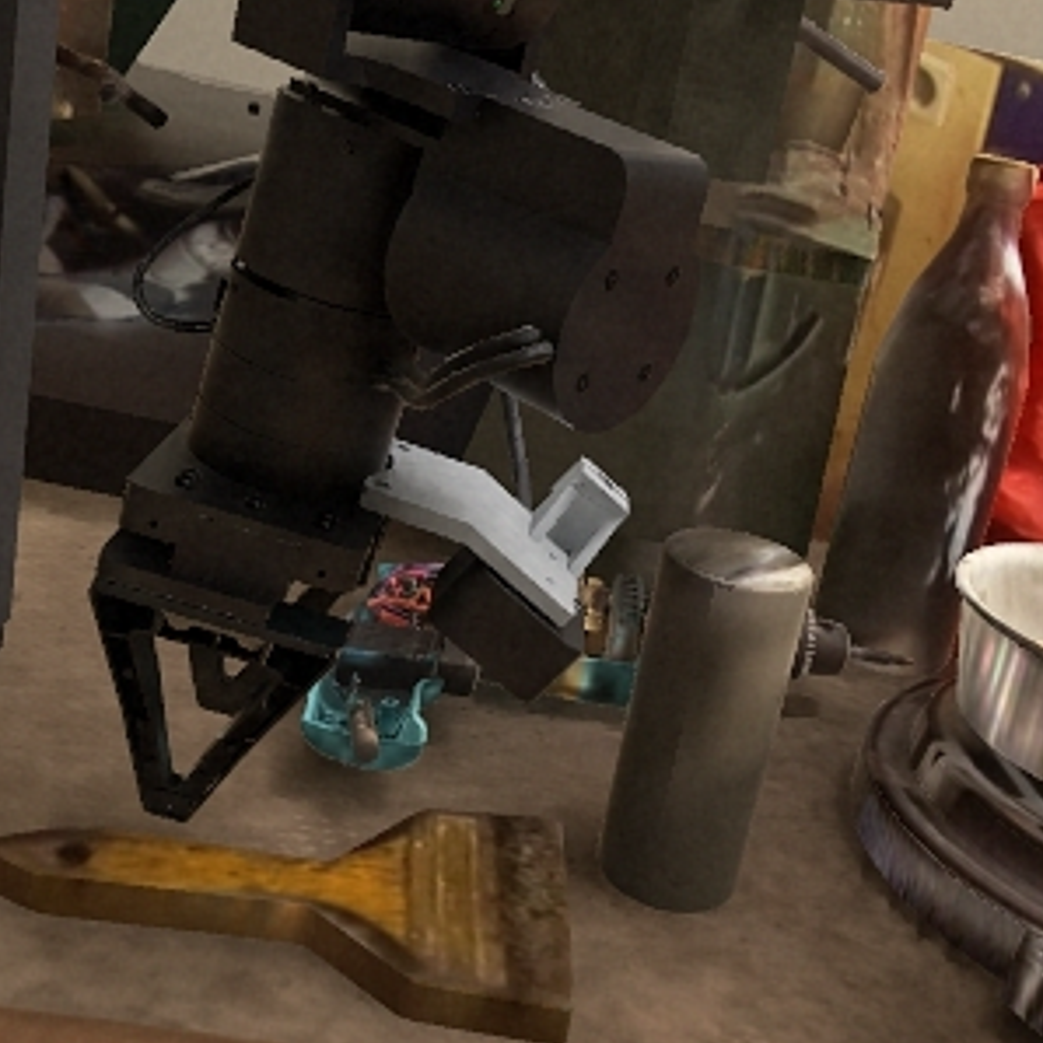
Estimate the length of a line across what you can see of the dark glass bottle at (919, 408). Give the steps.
Physical size: about 7.3 cm
Opposite edges: (865, 395), (1014, 432)
Size in the image = sqrt((1014 - 865)^2 + (432 - 395)^2) = 154 px
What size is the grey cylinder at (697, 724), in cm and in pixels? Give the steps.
Physical size: about 13.2 cm
Opposite edges: (652, 906), (746, 532)
Size in the image = sqrt((746 - 652)^2 + (906 - 532)^2) = 386 px
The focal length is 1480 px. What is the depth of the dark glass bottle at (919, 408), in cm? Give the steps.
Distance from the camera = focal length * physical size / size in the image = 1480 * 7.3 / 154 = 70.2 cm
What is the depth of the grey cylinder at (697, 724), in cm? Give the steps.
Distance from the camera = focal length * physical size / size in the image = 1480 * 13.2 / 386 = 50.6 cm
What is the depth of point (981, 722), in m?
0.591
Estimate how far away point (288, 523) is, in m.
0.392
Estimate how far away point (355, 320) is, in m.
0.396
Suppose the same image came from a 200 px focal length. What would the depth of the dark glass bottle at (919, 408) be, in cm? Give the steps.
Distance from the camera = focal length * physical size / size in the image = 200 * 7.3 / 154 = 9.5 cm
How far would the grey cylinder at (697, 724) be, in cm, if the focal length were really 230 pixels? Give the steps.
Distance from the camera = focal length * physical size / size in the image = 230 * 13.2 / 386 = 7.9 cm
